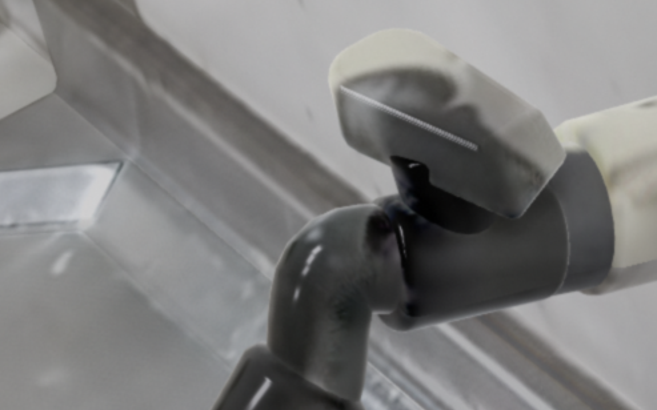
* **3D distance between the spot at pixel x=353, y=145 and the tap handle located at x=404, y=109:** 16 millimetres
* **viewer distance to the spot at pixel x=179, y=257:** 954 millimetres
* **the spot at pixel x=353, y=145 observed depth:** 555 millimetres
* **camera range to the tap handle located at x=404, y=109:** 542 millimetres
